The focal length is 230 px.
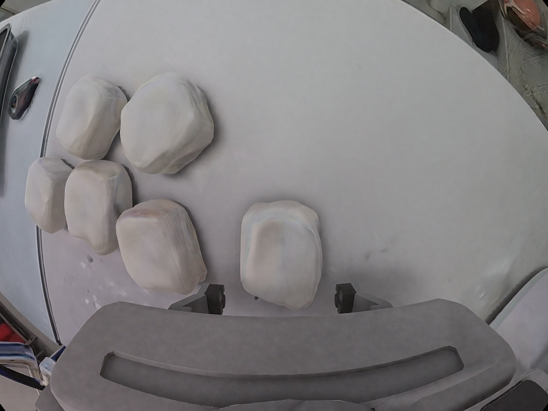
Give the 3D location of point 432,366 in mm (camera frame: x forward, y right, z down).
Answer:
(61, 62, 63)

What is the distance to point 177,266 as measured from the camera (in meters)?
0.177

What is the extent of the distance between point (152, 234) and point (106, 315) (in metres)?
0.095

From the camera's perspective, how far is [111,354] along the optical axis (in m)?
0.065

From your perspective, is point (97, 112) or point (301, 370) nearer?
point (301, 370)

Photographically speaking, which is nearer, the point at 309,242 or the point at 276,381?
the point at 276,381

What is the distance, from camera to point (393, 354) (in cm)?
7.0

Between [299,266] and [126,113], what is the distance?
192mm

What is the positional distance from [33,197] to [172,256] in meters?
0.208

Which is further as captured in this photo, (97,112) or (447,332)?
(97,112)

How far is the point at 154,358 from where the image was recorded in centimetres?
6.8

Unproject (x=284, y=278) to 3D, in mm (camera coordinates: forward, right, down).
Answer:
(187, 9, 60)

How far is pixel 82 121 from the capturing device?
0.162m

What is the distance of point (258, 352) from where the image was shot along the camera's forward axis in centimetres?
7.8

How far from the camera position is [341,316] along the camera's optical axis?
100 mm

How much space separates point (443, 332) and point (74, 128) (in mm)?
313

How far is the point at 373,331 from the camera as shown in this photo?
0.281ft
